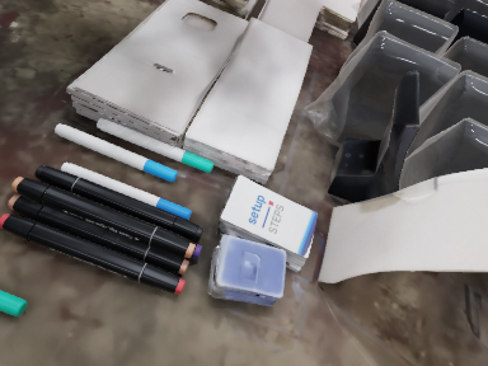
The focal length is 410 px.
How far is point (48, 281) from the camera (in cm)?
32.7
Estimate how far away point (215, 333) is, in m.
0.341
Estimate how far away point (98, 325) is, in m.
0.318
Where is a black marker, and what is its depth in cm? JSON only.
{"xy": [136, 229], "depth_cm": 34.1}
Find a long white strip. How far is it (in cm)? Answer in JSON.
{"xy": [418, 224], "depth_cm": 35.4}
